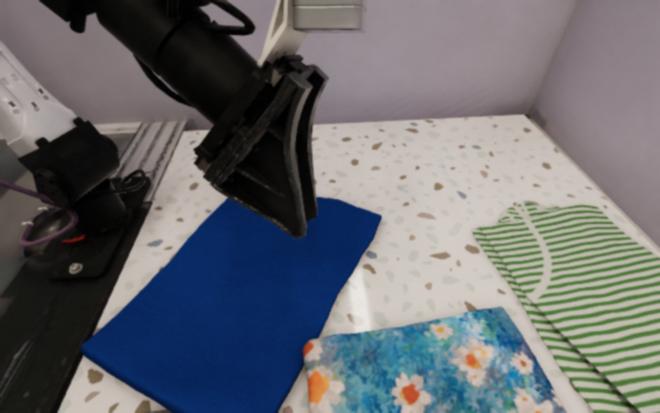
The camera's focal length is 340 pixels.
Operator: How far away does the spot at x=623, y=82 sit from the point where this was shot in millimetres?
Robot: 521 mm
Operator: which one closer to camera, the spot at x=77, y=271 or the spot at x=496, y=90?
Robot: the spot at x=77, y=271
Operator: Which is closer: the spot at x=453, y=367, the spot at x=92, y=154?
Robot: the spot at x=453, y=367
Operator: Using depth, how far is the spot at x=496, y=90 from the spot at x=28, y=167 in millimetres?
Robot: 790 mm
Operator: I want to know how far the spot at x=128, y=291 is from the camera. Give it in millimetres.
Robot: 425 mm
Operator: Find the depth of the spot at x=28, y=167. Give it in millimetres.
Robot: 402 mm
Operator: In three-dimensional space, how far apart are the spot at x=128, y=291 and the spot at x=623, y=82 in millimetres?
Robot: 759 mm
